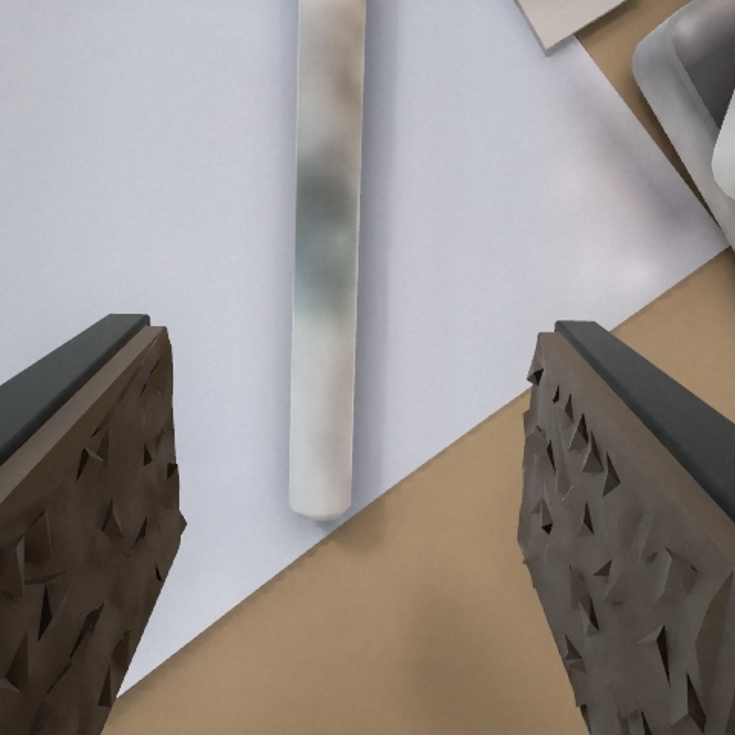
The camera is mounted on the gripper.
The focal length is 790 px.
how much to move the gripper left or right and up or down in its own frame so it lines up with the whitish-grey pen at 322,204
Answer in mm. It's 5 millimeters left and 20 millimeters up.
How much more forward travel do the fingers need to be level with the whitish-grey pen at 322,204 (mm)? About 45 millimeters.
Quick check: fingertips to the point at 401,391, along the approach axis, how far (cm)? 5.1 centimeters along the approach axis.
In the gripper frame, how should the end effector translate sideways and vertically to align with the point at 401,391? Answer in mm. Shift 8 millimeters right and 13 millimeters down.
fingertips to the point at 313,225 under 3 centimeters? No.
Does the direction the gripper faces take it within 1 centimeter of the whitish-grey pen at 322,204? No.
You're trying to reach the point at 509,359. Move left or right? Looks like right.
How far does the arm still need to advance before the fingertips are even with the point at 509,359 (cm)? 5.2 centimeters forward.
